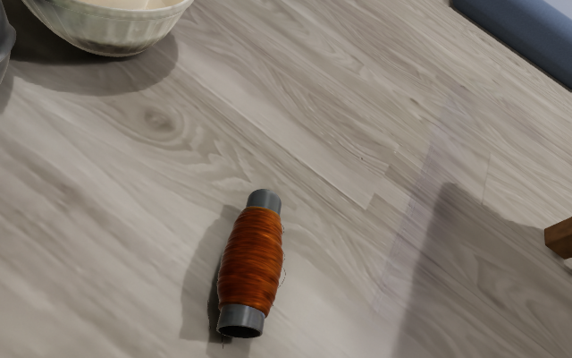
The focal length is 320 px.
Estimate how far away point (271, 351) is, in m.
0.25
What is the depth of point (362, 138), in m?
0.45
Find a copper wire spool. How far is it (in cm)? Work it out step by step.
Pixel: (260, 222)
Edge pixels: (242, 338), (259, 189)
Size in pixels = sqrt((259 - 242)**2 + (338 - 189)**2) = 150 px
Real size ~ 12.0 cm
Distance from the camera = focal length * real size / size in pixels = 320 * 12.0 / 150 = 25.6 cm
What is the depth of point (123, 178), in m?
0.28
